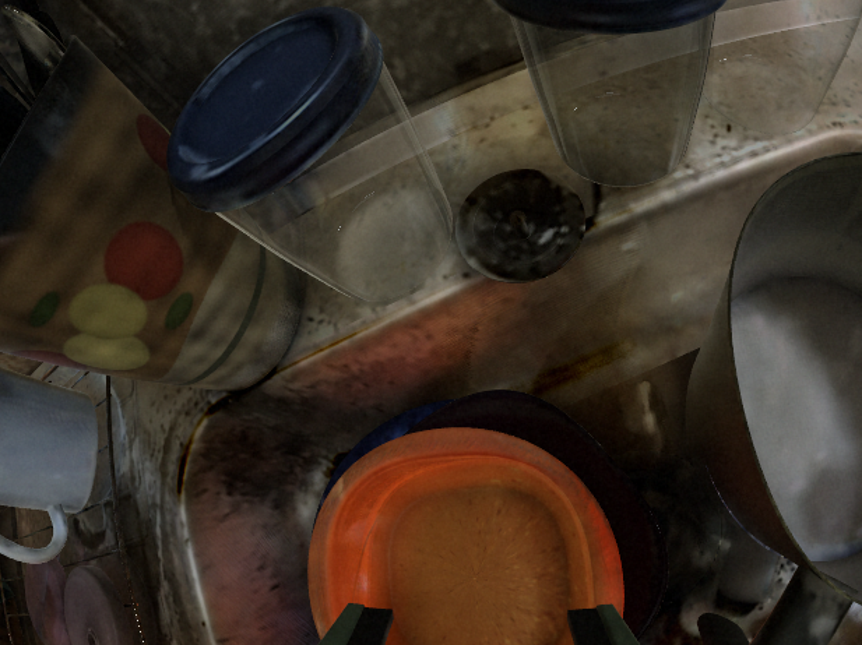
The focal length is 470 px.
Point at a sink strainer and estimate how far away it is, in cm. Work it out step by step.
Position in the image: (499, 215)
Edge pixels: (455, 226), (585, 226)
Size in pixels = 585 - 455 = 130 px
Physical size ≈ 5.6 cm
Distance from the camera = focal length × physical size / size in pixels = 470 × 5.6 / 130 = 20.2 cm
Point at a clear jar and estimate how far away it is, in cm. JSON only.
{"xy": [375, 228], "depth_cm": 15.7}
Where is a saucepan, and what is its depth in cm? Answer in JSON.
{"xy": [811, 406], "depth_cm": 20.8}
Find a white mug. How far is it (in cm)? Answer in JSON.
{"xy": [56, 429], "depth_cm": 18.1}
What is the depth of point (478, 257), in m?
0.195
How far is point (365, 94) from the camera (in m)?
0.118
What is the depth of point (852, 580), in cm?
13.5
